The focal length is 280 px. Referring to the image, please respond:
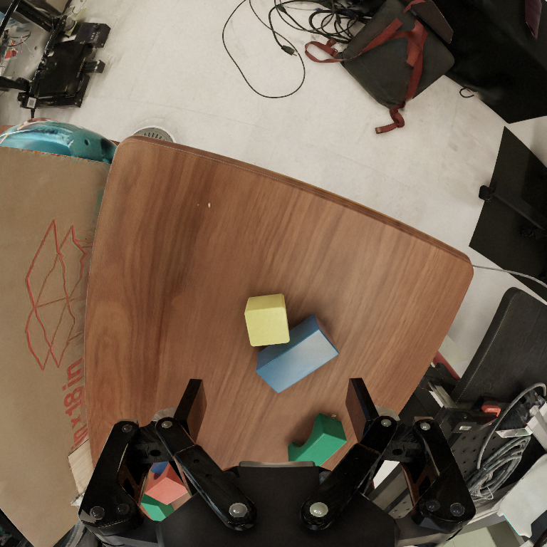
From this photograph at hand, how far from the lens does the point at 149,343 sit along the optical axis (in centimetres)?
23.5

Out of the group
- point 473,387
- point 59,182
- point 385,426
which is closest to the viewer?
point 385,426

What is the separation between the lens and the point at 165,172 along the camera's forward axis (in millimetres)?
199

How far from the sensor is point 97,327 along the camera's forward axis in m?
0.233

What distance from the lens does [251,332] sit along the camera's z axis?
19.8cm

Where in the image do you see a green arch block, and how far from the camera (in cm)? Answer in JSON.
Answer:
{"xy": [318, 448], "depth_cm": 22.8}

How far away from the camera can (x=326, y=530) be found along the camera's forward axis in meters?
0.062

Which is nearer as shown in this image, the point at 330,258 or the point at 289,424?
the point at 330,258

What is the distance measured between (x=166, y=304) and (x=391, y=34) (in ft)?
3.073

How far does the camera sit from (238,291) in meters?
0.222

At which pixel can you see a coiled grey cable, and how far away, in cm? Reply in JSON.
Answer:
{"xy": [483, 488], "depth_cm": 28.9}

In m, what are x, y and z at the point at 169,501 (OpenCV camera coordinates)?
(-0.111, 0.245, 0.219)

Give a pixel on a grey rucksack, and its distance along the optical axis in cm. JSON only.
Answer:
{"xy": [407, 60], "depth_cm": 61.8}

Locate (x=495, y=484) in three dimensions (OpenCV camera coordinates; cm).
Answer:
(39.2, 37.3, 28.4)

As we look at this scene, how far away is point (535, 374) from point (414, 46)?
2.862ft

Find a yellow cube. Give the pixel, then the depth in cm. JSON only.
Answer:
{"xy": [266, 322], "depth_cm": 19.6}

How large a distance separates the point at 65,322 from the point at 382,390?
1.057 feet

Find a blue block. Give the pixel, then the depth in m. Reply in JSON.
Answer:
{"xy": [308, 356], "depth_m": 0.203}

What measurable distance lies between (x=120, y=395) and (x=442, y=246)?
352 mm

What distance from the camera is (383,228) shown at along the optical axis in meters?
0.209

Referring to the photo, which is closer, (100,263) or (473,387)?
(100,263)

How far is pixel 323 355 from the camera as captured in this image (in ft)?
0.667
